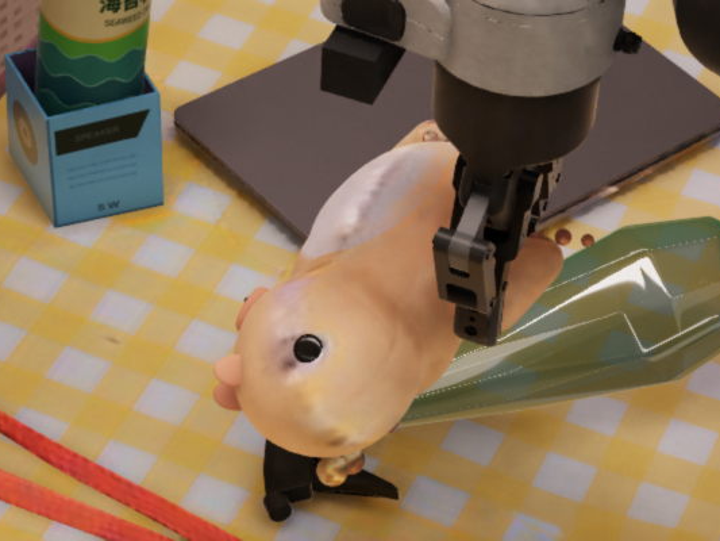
How far off is the red lanyard at [137, 497] from whoever took this picture? (Unit: m) Answer in JSON. -> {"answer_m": 1.43}
Judging from the image, how far is the red lanyard at [137, 497] from point [112, 479]? (Unit: m) Answer in JSON. -> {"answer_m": 0.02}
checking depth order, the blue box at [91, 149] or point [388, 413] nearer the camera? Answer in JSON. -> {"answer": "point [388, 413]"}
I want to know how far point [112, 479] is from the camera. (Unit: m) Answer in JSON. -> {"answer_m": 1.44}
How far from the camera would you say point [260, 244] is? (Unit: m) Answer in JSON. -> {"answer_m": 1.59}
Compute the depth of point [142, 172] in camera coordinates. (Unit: m) Answer in JSON. -> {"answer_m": 1.59}
